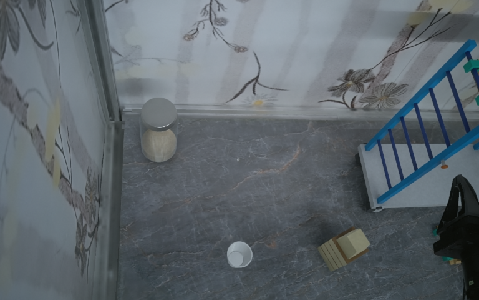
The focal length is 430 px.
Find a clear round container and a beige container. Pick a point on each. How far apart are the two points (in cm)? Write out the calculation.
Clear round container: at (154, 141), depth ≈ 76.2 cm
Beige container: at (345, 248), depth ≈ 74.0 cm
Gap across the image ≈ 38.1 cm
Depth gap = 76.2 - 74.0 = 2.2 cm
Straight-line distance = √(gap across the image² + depth gap²) = √(38.1² + 2.2²) = 38.2 cm
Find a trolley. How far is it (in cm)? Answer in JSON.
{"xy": [423, 166], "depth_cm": 67.6}
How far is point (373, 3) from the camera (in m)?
0.72
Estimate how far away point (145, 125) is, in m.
0.73
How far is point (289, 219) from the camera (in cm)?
84.3
